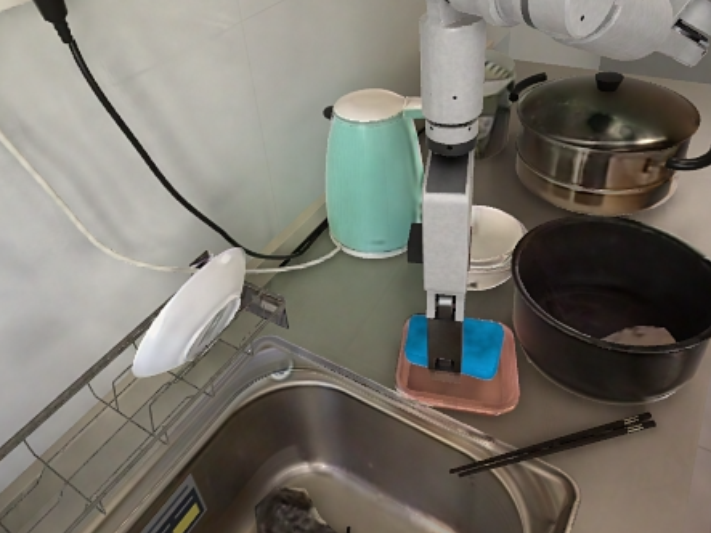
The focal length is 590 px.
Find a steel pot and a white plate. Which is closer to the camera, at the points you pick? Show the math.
Steel pot: at (644, 137), depth ≈ 89.1 cm
White plate: at (222, 276), depth ≈ 65.0 cm
Compare the depths: 65.0 < 89.1
Closer: white plate
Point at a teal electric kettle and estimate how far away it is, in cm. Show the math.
Pixel: (379, 172)
Opposite edges: (373, 88), (373, 252)
Apparent size = 252 - 88 = 164 px
Actual size ≈ 25.3 cm
Depth = focal length · actual size / apparent size = 590 · 25.3 / 164 = 91.0 cm
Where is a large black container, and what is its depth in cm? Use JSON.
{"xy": [568, 270], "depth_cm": 83.5}
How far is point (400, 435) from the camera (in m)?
0.737
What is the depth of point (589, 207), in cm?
95.8
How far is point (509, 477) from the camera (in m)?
0.631
